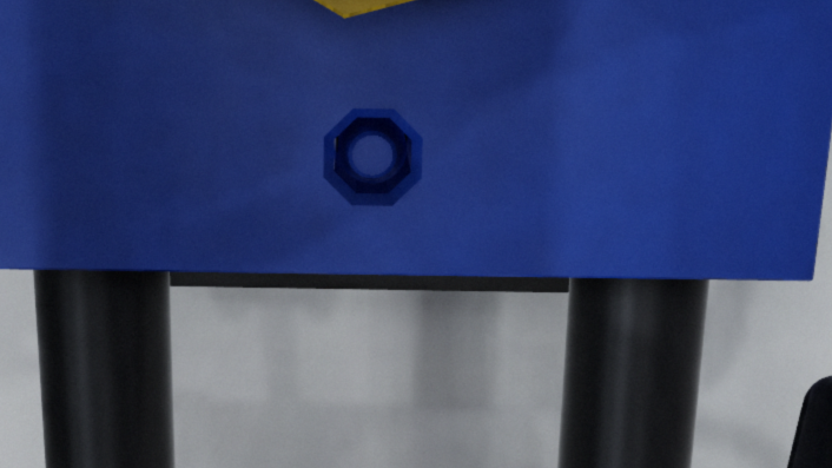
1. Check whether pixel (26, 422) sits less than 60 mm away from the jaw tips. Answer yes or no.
No.
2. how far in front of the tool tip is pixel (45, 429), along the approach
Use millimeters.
24 mm.
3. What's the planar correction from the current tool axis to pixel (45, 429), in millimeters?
Left by 24 mm / down by 15 mm.
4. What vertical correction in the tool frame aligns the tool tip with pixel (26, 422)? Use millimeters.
Down by 70 mm.
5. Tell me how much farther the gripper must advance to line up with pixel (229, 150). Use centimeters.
2.2 cm.
